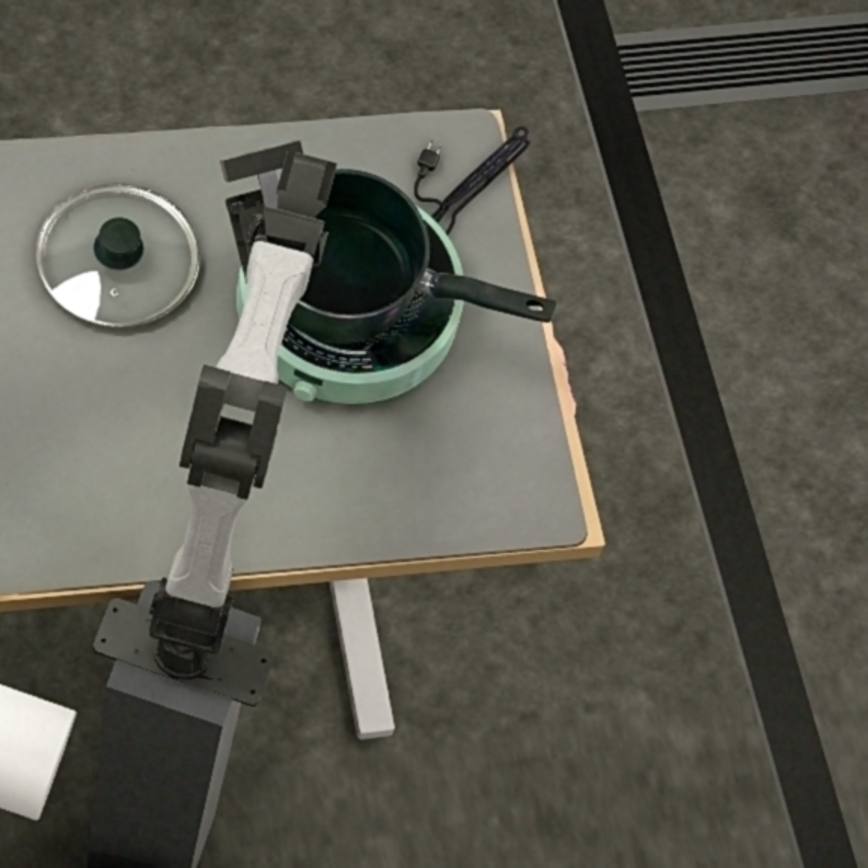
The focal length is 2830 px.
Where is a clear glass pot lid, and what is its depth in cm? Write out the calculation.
Location: (133, 270)
Opposite edges: (36, 254), (200, 254)
Apparent size = 200 - 36 = 164 px
True size ≈ 19.8 cm
Depth = focal length * true size / apparent size = 2830 * 19.8 / 164 = 341.7 cm
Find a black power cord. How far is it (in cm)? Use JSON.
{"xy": [430, 155], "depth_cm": 352.4}
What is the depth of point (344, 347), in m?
3.336
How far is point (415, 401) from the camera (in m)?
3.396
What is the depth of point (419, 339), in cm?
335.0
